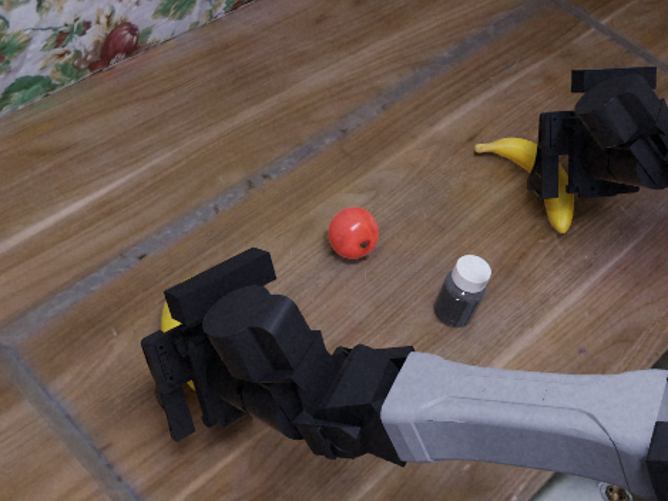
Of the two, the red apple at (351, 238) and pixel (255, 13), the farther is pixel (255, 13).
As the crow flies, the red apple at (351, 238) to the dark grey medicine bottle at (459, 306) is 14 cm.
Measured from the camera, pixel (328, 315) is 100 cm away.
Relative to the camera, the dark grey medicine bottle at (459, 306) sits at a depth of 98 cm.
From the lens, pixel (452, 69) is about 131 cm away.
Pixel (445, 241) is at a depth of 110 cm.
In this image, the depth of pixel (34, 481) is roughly 81 cm.
